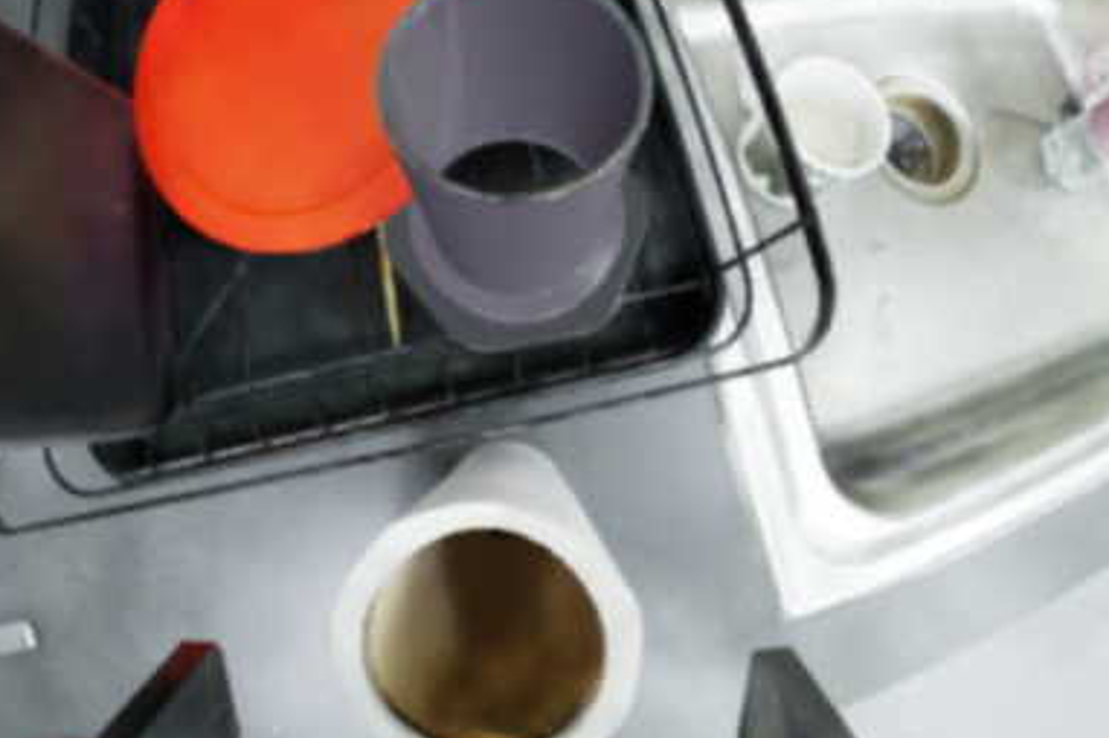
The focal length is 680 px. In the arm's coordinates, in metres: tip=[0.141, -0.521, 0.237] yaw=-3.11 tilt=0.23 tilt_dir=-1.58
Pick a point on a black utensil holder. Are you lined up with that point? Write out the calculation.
Black utensil holder: pixel (42, 167)
Going straight down, the gripper lands at: (509, 515)
Gap right in the picture ≈ -0.163 m
Gap up in the picture ≈ 0.128 m
Picture right, in the arm's axes = (cos(yaw), sin(yaw)) = (cos(-3.11), sin(-3.11)) = (-1.000, -0.032)
Picture up, in the arm's axes = (-sin(yaw), cos(yaw)) = (0.032, -1.000)
Move = gap right × picture right + gap up × picture up = -0.163 × (-1.000, -0.032) + 0.128 × (0.032, -1.000) = (0.167, -0.123) m
Target = tip + move = (0.141, -0.521) + (0.167, -0.123) = (0.308, -0.644) m
Distance to move = √(0.167² + (-0.123)²) = 0.207 m
Lined up (within 0.02 m)? 0.207 ≥ 0.02, so no
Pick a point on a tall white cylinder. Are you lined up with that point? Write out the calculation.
Tall white cylinder: pixel (535, 637)
Going straight down, the gripper lands at: (509, 515)
Gap right in the picture ≈ 0.009 m
Gap up in the picture ≈ -0.009 m
Picture right, in the arm's axes = (cos(yaw), sin(yaw)) = (cos(-3.11), sin(-3.11)) = (-1.000, -0.032)
Picture up, in the arm's axes = (-sin(yaw), cos(yaw)) = (0.032, -1.000)
Move = gap right × picture right + gap up × picture up = 0.009 × (-1.000, -0.032) + (-0.009) × (0.032, -1.000) = (-0.009, 0.009) m
Target = tip + move = (0.141, -0.521) + (-0.009, 0.009) = (0.132, -0.512) m
Distance to move = √((-0.009)² + 0.009²) = 0.013 m
Lined up (within 0.02 m)? 0.013 < 0.02, so yes
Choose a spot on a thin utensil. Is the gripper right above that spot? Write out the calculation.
Thin utensil: pixel (13, 637)
Going straight down, the gripper lands at: (509, 515)
Gap right in the picture ≈ -0.288 m
Gap up in the picture ≈ -0.088 m
Picture right, in the arm's axes = (cos(yaw), sin(yaw)) = (cos(-3.11), sin(-3.11)) = (-1.000, -0.032)
Picture up, in the arm's axes = (-sin(yaw), cos(yaw)) = (0.032, -1.000)
Move = gap right × picture right + gap up × picture up = -0.288 × (-1.000, -0.032) + (-0.088) × (0.032, -1.000) = (0.285, 0.097) m
Target = tip + move = (0.141, -0.521) + (0.285, 0.097) = (0.426, -0.424) m
Distance to move = √(0.285² + 0.097²) = 0.301 m
Lined up (within 0.02 m)? 0.301 ≥ 0.02, so no
